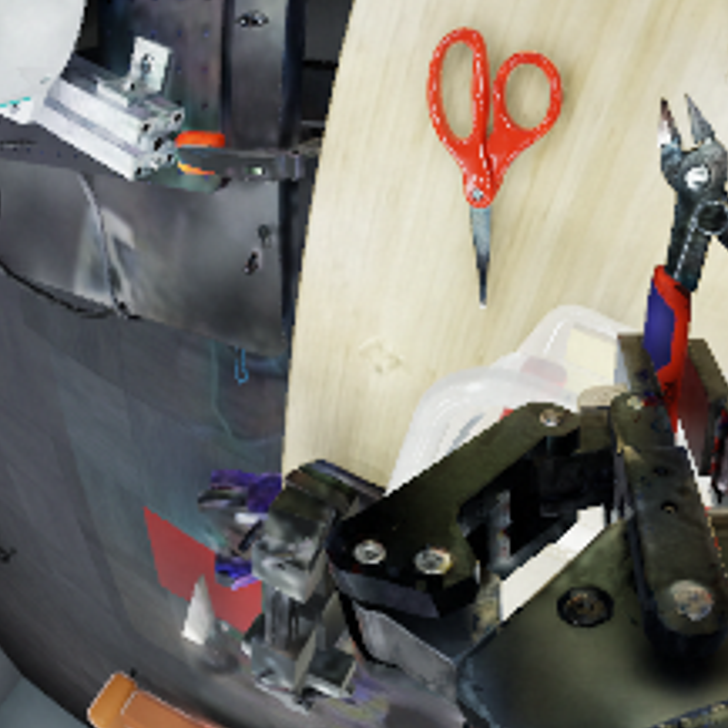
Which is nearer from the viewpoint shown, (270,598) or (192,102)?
(192,102)

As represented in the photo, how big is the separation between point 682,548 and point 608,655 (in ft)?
0.060

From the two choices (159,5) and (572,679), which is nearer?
(572,679)

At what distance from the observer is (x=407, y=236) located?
37.1cm

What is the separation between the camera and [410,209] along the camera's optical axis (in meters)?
0.360

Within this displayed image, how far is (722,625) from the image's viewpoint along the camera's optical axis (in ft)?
0.200

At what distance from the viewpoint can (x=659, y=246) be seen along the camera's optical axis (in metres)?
0.300

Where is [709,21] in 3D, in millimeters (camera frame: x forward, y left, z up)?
(229, -153, 166)

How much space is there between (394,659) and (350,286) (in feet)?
1.093

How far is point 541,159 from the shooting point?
30.7 cm

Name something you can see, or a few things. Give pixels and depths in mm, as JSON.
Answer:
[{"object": "red scissors", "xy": [478, 172], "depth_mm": 317}]

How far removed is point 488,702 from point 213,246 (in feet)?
1.465

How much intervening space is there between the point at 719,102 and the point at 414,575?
0.914 ft

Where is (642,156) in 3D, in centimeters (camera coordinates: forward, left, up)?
(28.0, -13.7, 10.8)

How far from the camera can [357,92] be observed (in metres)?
0.337

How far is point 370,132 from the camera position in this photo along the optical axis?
34.7 cm

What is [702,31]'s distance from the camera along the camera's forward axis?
0.765 ft

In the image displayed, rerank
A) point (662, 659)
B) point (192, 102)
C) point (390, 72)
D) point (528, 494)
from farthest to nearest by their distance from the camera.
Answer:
point (192, 102)
point (390, 72)
point (528, 494)
point (662, 659)
